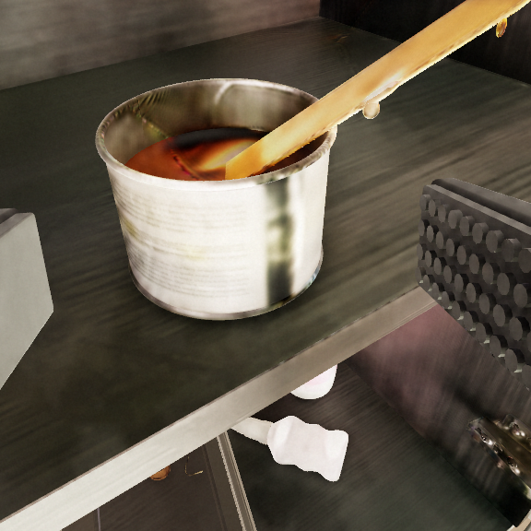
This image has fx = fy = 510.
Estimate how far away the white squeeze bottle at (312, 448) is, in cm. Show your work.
True span ≈ 7.2 cm
Endpoints: (268, 435), (343, 458)
Span in the image = √((343 − 268)² + (458 − 435)²) = 78 px
Depth = focal length × true span / span in the image = 510 × 7.2 / 78 = 47.1 cm
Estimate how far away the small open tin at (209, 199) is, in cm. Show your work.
True span ≈ 5.9 cm
Endpoints: (114, 199), (325, 199)
Span in the image = 325 − 114 = 211 px
Depth = focal length × true span / span in the image = 510 × 5.9 / 211 = 14.3 cm
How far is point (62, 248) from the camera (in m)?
0.179
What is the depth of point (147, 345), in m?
0.144
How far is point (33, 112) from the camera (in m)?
0.270
